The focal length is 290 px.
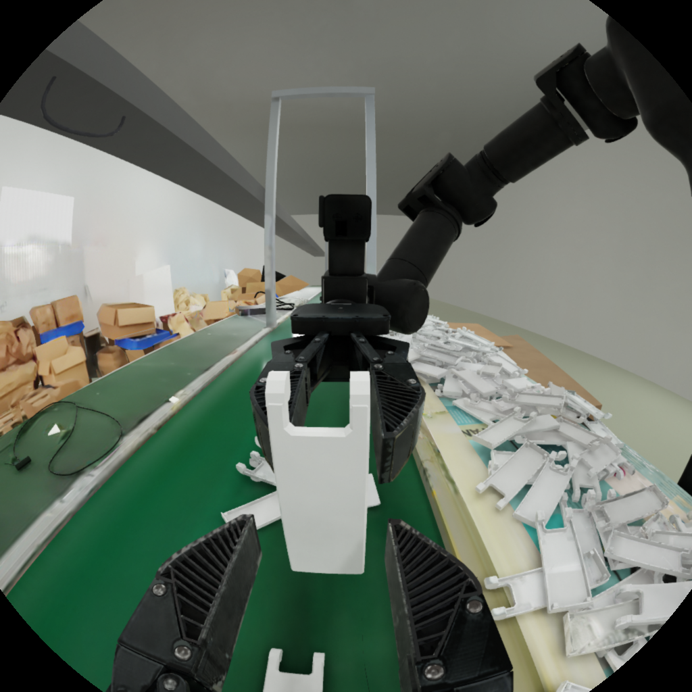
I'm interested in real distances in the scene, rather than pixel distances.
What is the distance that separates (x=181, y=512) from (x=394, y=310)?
353 millimetres

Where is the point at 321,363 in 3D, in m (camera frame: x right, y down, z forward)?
(-0.017, 0.012, 0.199)

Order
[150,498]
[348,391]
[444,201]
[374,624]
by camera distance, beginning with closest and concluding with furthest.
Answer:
[374,624], [150,498], [444,201], [348,391]

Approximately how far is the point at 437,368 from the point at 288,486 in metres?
0.530

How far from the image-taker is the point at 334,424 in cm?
47.5

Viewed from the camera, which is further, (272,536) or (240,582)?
(272,536)

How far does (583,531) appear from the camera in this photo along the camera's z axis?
178 millimetres

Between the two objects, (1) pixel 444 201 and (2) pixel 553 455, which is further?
(1) pixel 444 201

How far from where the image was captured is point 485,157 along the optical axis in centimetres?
37.3

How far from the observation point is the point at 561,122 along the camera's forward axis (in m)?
0.240

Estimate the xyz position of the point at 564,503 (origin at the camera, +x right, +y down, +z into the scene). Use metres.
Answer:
(0.237, 0.171, 0.220)

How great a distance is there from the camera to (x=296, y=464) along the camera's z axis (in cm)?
10.4

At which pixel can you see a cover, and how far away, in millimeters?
(319, 518), 109 millimeters

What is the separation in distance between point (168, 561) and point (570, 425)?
0.490m

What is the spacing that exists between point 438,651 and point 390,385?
116 millimetres

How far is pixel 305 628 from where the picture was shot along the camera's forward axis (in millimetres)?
145

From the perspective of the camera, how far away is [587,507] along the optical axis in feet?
0.603

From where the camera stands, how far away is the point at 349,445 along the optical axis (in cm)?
10.2
